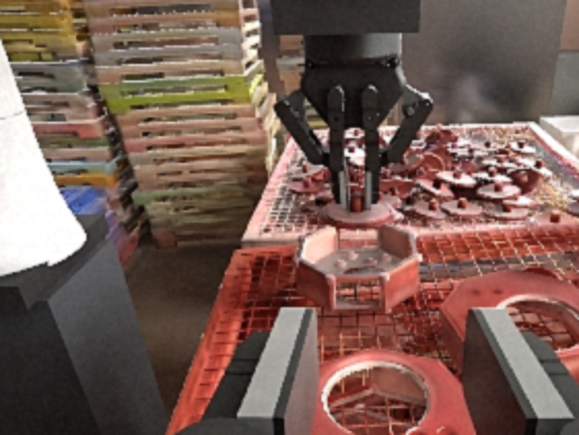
Input: Relative to the camera, is the red mesh tray at <565, 238> nearer than the reddish disc at <357, 219>? Write 1 for yes and 0 for no.
Output: 0
Input: Relative to the camera, is the spot at <316, 15> nearer than the spot at <577, 405>? Write 1 for yes and 0 for no.
Output: 0
Input: Relative to the camera, is the spot at <324, 384> nearer than the spot at <250, 256>? Write 1 for yes and 0 for no.
Output: 1
